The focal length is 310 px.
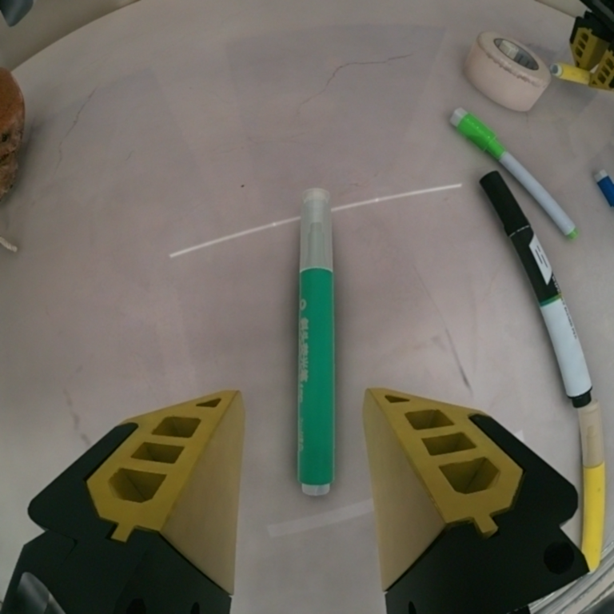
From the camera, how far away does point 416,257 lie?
153mm

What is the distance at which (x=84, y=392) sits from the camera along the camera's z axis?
0.446 ft

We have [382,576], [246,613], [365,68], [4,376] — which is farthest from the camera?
[365,68]

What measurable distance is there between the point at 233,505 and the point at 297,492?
2.52 inches

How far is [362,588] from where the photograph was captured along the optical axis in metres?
0.116

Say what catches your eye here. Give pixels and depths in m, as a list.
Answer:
- yellow pen (597, 500): 0.109 m
- tape roll (528, 85): 0.153 m
- light green pen cap (471, 132): 0.165 m

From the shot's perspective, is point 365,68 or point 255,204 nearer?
point 255,204

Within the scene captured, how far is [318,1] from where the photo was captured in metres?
0.213

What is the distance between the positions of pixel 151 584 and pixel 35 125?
0.348 metres

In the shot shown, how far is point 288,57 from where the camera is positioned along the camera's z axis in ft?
0.615

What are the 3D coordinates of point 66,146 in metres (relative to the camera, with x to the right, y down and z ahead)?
(-0.187, -0.125, 0.172)

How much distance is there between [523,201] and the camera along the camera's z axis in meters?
0.163

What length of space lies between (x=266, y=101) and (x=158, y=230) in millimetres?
110

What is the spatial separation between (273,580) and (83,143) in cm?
30.7

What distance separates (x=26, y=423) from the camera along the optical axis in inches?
5.12

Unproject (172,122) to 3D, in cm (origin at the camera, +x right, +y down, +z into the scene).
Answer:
(-9.0, -12.3, 17.2)

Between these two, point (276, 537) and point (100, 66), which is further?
point (100, 66)

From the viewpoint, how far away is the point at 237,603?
0.370 ft
